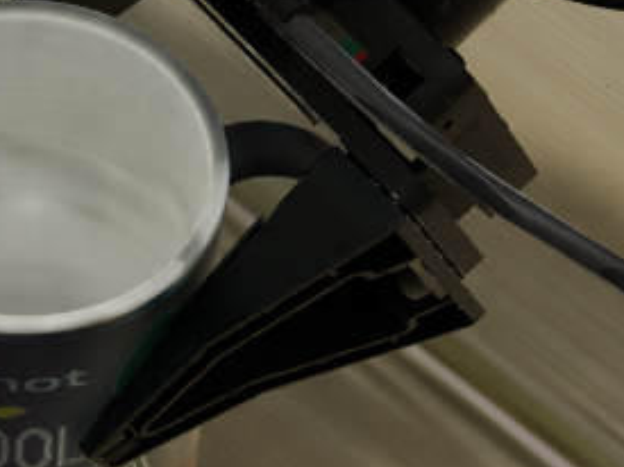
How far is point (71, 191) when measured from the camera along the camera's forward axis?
68.8 cm

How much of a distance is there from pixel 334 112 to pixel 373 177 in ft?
0.082

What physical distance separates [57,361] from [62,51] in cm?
7.3

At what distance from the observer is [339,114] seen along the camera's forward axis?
60.6cm

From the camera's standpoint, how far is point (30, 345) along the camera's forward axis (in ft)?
1.982

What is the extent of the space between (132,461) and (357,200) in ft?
0.280

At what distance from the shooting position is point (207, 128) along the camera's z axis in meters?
0.631

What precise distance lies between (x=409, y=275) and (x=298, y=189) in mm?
39

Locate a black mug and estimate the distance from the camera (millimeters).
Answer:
(5, 200), 693 millimeters

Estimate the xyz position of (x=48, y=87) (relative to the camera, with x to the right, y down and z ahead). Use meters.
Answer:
(-0.053, -0.029, 0.662)

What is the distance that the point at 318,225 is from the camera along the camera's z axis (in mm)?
605

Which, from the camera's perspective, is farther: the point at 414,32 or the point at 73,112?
the point at 73,112

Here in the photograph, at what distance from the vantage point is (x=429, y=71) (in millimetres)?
605

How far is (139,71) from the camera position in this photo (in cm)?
64.7

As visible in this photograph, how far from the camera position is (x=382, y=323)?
2.129 ft

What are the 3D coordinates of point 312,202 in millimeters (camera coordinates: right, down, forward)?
(0, -6, 606)
